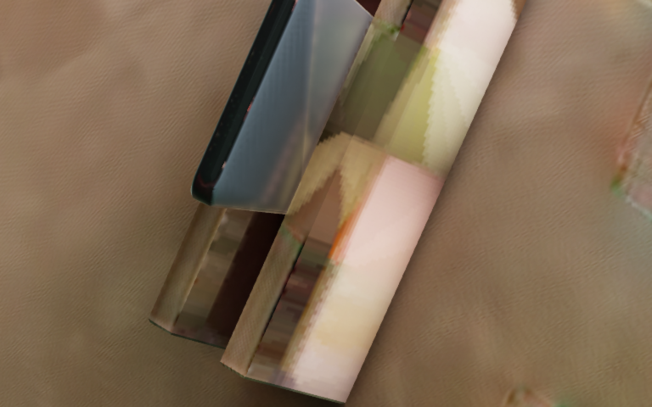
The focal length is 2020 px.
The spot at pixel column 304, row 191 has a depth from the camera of 0.72 metres.
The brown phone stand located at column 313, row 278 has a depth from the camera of 0.72 metres.
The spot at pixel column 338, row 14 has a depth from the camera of 0.66 metres.
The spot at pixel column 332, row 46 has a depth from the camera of 0.67 metres.
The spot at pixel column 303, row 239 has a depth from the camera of 0.71 metres.
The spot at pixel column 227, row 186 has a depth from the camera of 0.61 metres.
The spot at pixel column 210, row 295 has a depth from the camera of 0.75 metres.
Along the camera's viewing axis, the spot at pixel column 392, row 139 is 0.73 metres out.
